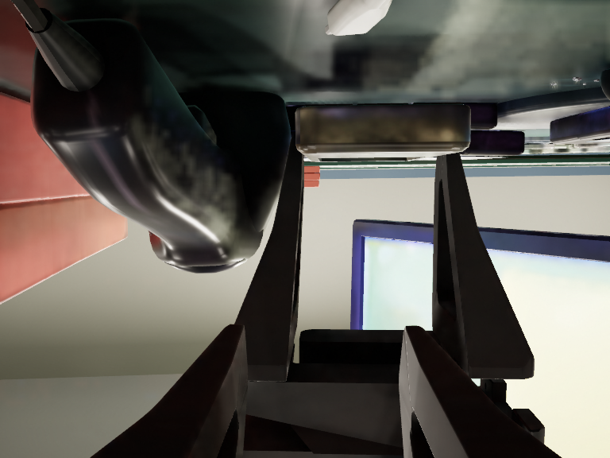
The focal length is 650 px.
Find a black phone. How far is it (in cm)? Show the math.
Position in the image: (331, 130)
Endpoints: (295, 133), (470, 131)
Size in the image = sqrt((470 - 295)**2 + (133 - 131)**2) = 175 px
Actual size ~ 4.6 cm
Distance from the camera = focal length * actual size / size in the image = 650 * 4.6 / 175 = 17.1 cm
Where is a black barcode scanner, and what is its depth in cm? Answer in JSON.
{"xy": [188, 211], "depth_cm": 19.0}
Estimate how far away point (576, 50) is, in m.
0.191
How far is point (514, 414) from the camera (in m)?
0.206
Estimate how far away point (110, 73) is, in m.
0.137
